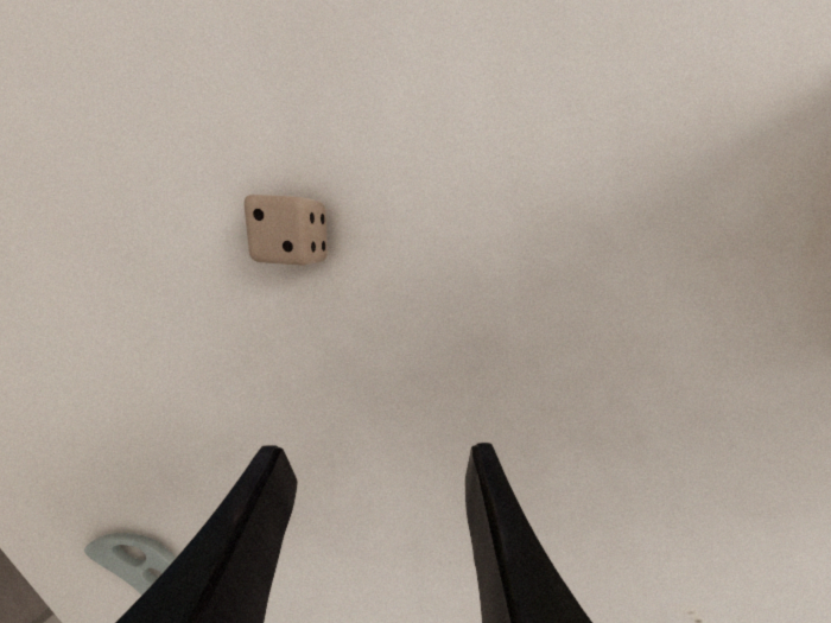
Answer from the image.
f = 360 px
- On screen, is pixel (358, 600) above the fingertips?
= no
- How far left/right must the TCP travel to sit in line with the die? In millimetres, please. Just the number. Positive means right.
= -39
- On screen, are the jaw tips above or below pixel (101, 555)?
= above
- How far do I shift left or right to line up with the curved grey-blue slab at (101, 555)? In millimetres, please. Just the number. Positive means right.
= -249
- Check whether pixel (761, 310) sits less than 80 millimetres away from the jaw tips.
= no
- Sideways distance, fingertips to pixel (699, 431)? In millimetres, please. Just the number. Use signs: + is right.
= 169
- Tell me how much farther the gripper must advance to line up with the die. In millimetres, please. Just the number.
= 99
